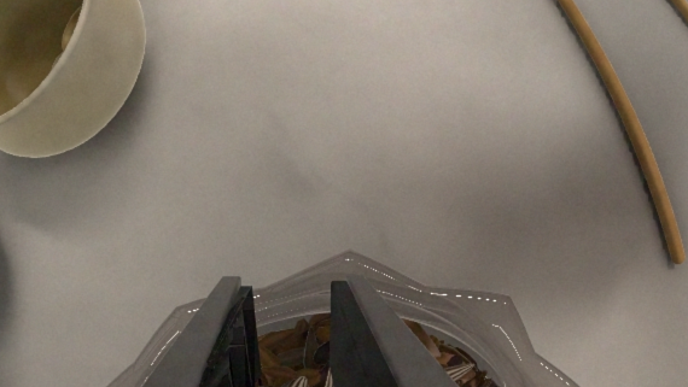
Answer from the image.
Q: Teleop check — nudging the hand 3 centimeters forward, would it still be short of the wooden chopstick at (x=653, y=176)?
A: Yes.
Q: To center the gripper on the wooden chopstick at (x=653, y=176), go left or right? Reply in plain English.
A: With the gripper as reference, the wooden chopstick at (x=653, y=176) sits to the right.
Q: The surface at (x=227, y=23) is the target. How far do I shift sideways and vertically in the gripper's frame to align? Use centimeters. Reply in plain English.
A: The in-plane displacement from the gripper axis to the surface at (x=227, y=23) amounts to 2.4 centimeters left and 8.8 centimeters up.
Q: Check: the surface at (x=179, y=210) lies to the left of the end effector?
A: Yes.
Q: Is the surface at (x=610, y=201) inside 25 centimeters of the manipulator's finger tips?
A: Yes.
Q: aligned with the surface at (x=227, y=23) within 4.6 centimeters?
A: No.
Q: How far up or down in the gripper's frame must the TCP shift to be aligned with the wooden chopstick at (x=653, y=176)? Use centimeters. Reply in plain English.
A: For the arm to point straight at the wooden chopstick at (x=653, y=176), its up/down shift in the gripper's frame is 3.5 centimeters up.
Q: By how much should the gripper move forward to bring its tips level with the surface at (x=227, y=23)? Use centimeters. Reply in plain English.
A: Along where the gripper points, the separation between its tips and the surface at (x=227, y=23) is 8.1 centimeters.
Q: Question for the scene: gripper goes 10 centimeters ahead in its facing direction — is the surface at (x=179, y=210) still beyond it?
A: No.
